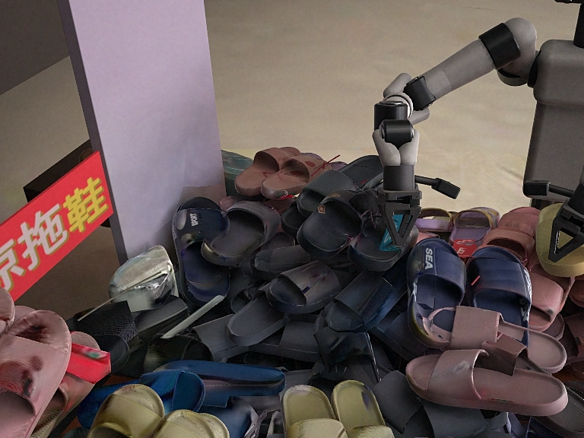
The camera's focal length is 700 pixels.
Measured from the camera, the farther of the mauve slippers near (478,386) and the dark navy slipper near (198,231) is the dark navy slipper.
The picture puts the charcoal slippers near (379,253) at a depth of 1.36 m.
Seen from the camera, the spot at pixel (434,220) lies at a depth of 1.60 m.
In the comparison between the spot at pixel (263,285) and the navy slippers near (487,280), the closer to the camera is the navy slippers near (487,280).
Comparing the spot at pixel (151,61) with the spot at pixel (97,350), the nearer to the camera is the spot at pixel (97,350).
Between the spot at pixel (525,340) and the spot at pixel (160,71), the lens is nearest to the spot at pixel (525,340).
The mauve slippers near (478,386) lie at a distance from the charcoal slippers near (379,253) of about 0.32 m.
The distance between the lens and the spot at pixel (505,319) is 1.31 m.
